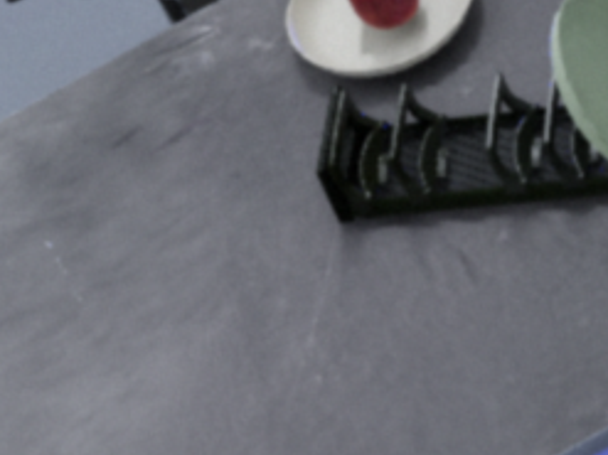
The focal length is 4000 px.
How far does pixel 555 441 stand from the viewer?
3.622m

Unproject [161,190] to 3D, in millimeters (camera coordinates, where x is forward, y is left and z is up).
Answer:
(3991, 143, 37)

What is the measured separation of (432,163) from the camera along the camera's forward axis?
3875 millimetres

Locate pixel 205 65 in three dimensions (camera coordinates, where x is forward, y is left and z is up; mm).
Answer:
(4092, 101, 166)

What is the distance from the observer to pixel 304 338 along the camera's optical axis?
3800mm

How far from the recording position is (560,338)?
145.73 inches

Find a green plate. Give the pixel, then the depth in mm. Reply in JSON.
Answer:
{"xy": [589, 25], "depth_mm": 3791}

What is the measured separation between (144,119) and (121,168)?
6.6 cm

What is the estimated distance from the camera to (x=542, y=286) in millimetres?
3750

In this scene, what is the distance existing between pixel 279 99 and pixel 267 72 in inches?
1.75

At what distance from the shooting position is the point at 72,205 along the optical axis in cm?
401.5

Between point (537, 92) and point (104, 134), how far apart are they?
1.505ft

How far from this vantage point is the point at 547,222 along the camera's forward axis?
3.802m

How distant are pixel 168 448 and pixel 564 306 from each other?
39.5cm

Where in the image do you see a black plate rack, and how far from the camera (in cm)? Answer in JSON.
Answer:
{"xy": [446, 163], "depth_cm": 388.3}

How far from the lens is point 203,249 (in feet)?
12.855
